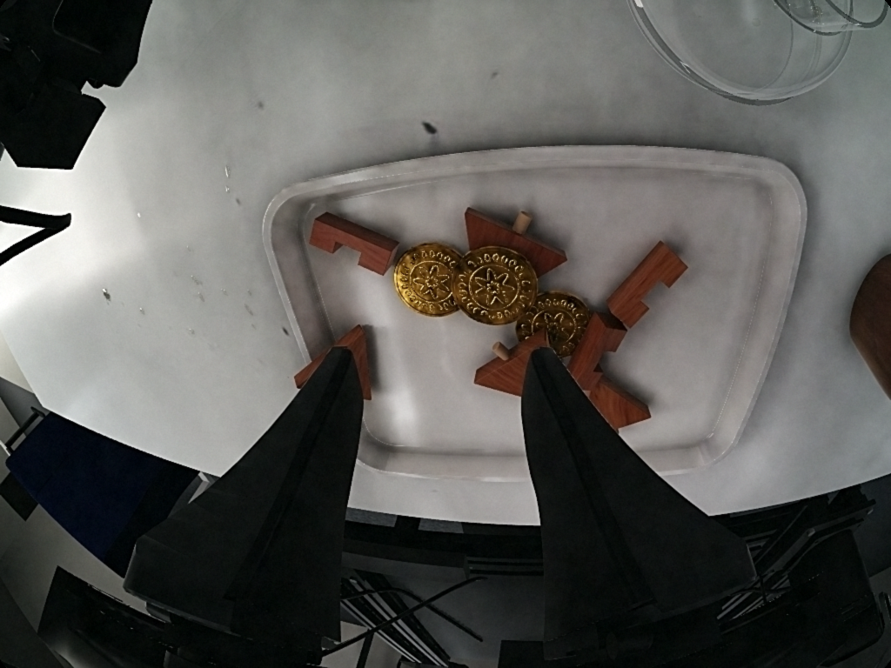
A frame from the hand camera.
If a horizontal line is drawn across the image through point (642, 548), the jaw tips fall above it.
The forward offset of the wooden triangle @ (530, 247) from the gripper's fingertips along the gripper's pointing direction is 0.06 m.
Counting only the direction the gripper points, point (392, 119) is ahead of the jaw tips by 0.09 m.
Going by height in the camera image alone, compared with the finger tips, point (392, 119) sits higher.
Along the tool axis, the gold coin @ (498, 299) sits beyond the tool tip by 0.06 m.
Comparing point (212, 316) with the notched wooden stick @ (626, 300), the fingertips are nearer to the notched wooden stick @ (626, 300).
